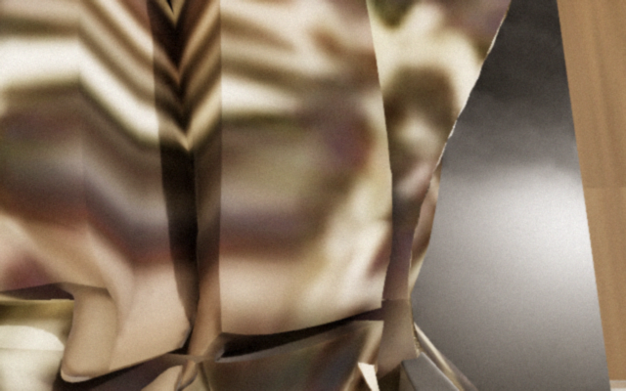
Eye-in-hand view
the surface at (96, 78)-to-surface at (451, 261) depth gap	177mm.
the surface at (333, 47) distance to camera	89mm.
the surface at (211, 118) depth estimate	88mm.
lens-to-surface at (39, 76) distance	83mm.
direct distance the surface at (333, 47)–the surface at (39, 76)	41mm.
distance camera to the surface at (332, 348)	91mm.
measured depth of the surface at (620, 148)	1054mm.
